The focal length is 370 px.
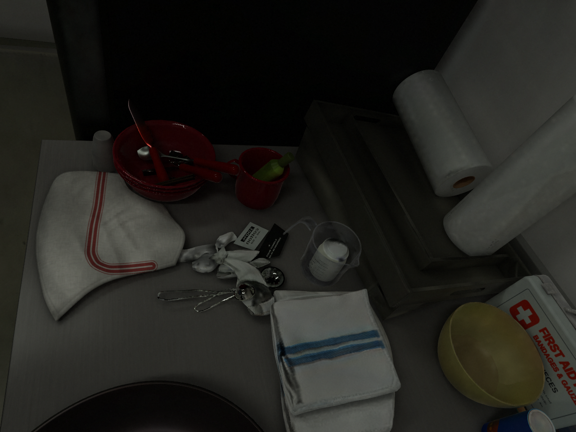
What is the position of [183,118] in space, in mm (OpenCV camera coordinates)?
(-202, -189, 723)

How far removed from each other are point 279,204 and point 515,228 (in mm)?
403

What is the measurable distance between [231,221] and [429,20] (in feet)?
1.73

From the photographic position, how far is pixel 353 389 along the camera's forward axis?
47.4 centimetres

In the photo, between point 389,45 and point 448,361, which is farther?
point 389,45

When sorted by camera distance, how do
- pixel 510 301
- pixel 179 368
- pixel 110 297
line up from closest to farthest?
pixel 179 368, pixel 110 297, pixel 510 301

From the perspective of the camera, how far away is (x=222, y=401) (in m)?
0.42

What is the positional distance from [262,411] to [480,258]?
0.44 m

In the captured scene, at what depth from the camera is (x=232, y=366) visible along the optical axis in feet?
1.67

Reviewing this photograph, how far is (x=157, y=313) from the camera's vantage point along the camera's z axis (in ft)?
1.72

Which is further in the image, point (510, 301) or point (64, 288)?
point (510, 301)

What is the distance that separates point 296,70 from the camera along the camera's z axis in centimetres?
70.8

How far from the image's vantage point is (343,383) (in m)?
0.48

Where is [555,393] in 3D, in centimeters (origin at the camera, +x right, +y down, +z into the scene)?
(39.1, 25.9, 54.4)

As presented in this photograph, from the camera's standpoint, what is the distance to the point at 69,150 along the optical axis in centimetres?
66.2

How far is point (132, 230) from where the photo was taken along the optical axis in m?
0.57

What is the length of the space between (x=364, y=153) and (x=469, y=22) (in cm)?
37.3
